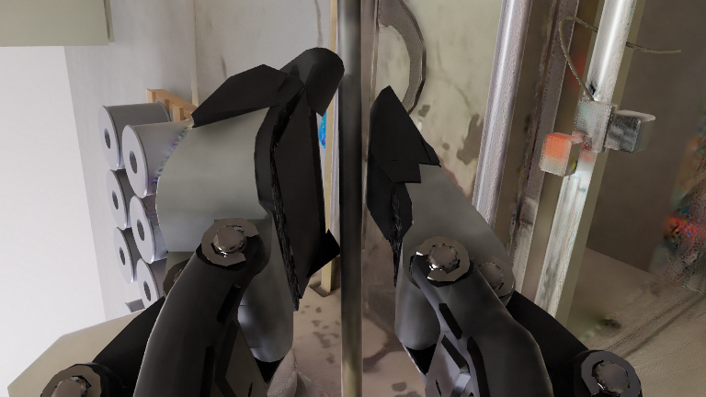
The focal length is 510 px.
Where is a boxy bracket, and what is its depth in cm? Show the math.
Position in the image: (596, 118)
Edges: (567, 175), (586, 98)
Size in pixels = sqrt((586 - 567)^2 + (175 - 98)^2) = 79 px
Physical size ≈ 6.6 cm
Distance from the camera = focal length * physical size / size in pixels = 510 * 6.6 / 79 = 42.6 cm
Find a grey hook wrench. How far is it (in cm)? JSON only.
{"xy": [404, 15], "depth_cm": 57.1}
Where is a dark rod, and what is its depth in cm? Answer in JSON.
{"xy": [348, 354], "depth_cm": 12.6}
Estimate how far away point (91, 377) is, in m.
0.078
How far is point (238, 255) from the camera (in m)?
0.077
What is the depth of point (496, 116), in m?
0.446
